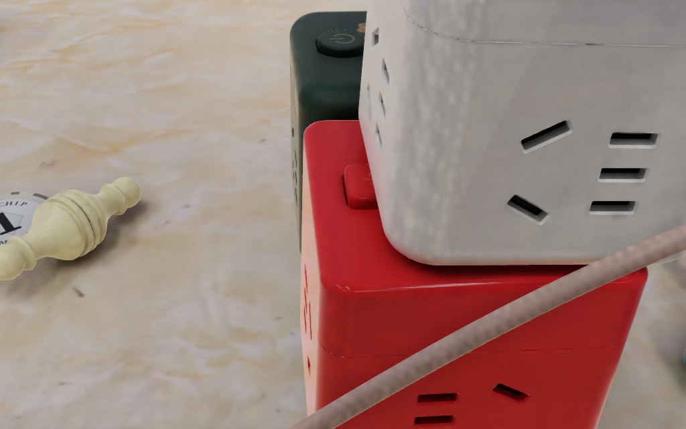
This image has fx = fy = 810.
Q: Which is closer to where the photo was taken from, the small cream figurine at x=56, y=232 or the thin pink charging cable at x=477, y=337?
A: thin pink charging cable
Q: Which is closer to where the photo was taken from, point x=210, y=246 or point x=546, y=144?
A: point x=546, y=144
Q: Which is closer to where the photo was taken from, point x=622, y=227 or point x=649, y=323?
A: point x=622, y=227
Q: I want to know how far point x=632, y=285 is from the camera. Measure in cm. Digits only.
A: 14.2
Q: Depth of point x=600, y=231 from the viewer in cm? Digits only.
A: 13.5
